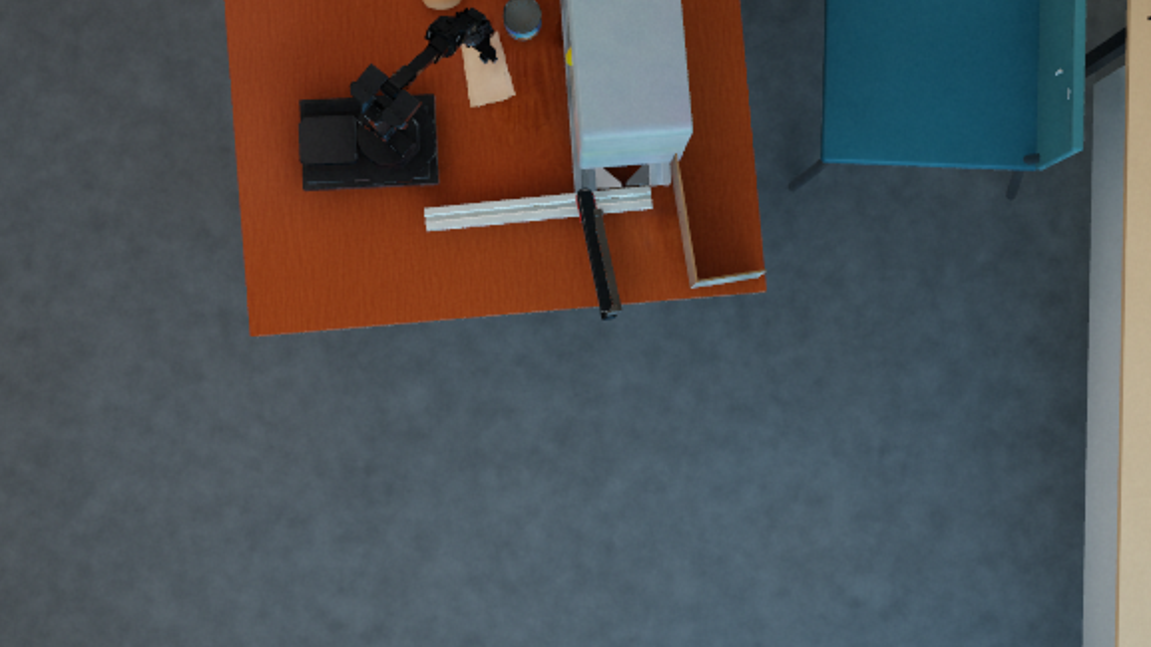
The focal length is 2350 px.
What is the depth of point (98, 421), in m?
4.806
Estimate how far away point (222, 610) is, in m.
4.791
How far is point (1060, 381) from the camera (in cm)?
491.7
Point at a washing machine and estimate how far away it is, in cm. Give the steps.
Pixel: (606, 14)
Endpoints: (567, 36), (682, 26)
Size in the image = √((682 - 567)² + (36 - 26)²) = 115 px
Physical size ≈ 18.3 cm
Depth = focal length × physical size / size in the image = 2350 × 18.3 / 115 = 374.0 cm
